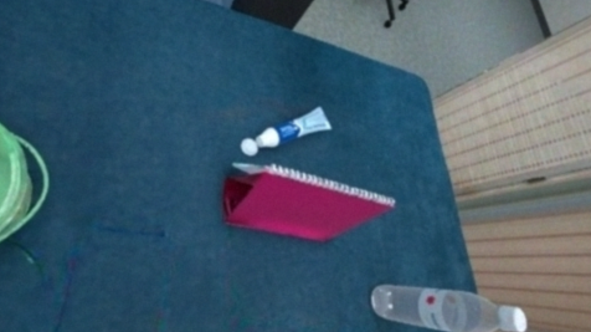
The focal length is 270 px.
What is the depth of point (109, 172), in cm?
37.9
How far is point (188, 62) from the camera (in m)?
0.47
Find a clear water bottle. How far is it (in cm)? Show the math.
Position in the image: (424, 304)
Edge pixels: (433, 328), (439, 289)
Size in pixels = √((439 - 433)² + (328 - 289)²) = 39 px
Real size ≈ 6.0 cm
Distance from the camera = focal length · real size / size in pixels = 270 · 6.0 / 39 = 41.5 cm
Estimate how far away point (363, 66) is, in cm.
70.1
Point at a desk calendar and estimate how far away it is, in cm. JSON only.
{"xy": [282, 192], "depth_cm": 34.9}
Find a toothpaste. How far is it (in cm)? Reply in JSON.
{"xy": [308, 123], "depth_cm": 54.2}
